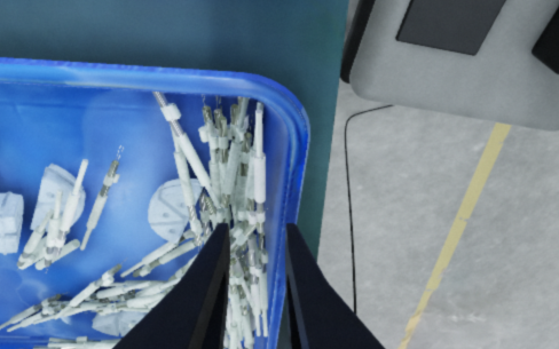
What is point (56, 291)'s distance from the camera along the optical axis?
250 mm

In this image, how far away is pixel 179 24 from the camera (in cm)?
14.5

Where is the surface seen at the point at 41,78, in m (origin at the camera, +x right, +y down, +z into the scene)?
(-0.077, -0.031, 0.125)

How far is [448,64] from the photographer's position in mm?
712

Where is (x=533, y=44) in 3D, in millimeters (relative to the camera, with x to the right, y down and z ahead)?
(440, -227, 691)

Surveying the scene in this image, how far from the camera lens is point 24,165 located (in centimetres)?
18.3

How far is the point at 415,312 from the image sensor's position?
1.617 meters

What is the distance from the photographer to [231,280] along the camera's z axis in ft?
0.654

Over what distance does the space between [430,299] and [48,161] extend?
1.606 m

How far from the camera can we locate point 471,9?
641mm

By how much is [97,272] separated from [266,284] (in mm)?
106

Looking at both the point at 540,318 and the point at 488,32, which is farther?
the point at 540,318

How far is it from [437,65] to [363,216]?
0.624 metres

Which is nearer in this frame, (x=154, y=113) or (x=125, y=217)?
(x=154, y=113)

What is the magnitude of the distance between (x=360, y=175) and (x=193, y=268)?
106.1 centimetres

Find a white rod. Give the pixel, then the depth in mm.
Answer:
[38, 316], 254 mm

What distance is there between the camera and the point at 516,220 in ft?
4.167

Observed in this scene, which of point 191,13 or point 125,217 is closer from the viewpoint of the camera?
point 191,13
